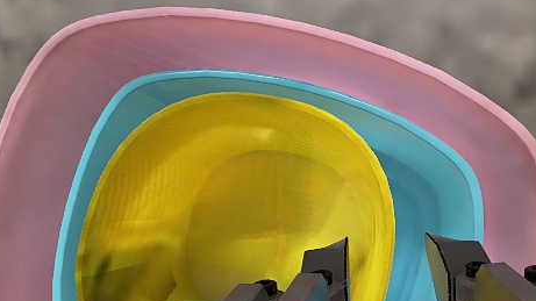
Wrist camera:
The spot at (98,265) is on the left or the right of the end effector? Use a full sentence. Compared with the jaws, the spot at (98,265) is off to the left.
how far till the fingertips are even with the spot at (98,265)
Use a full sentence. Looking down the gripper's axis, the fingertips are behind the spot at (98,265) by 0.6 centimetres.
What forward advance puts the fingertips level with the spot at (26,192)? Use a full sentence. Looking down the gripper's axis, the fingertips are behind the spot at (26,192) by 0.6 centimetres.
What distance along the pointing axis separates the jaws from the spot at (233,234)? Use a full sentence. Measured along the approach axis, the fingertips are short of the spot at (233,234) by 6.5 centimetres.
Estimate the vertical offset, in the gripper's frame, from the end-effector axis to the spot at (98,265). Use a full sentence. Aligning the fingers with the spot at (98,265), as seen in the wrist camera, takes a vertical move of 1.1 centimetres down.
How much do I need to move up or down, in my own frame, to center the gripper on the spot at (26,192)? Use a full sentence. To bring the jaws onto the spot at (26,192) vertically in the wrist view, the gripper should travel 1.4 centimetres up.
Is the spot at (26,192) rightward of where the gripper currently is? no
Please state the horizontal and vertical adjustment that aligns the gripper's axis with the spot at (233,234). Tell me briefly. You'd move 6.0 centimetres to the left and 1.7 centimetres down.
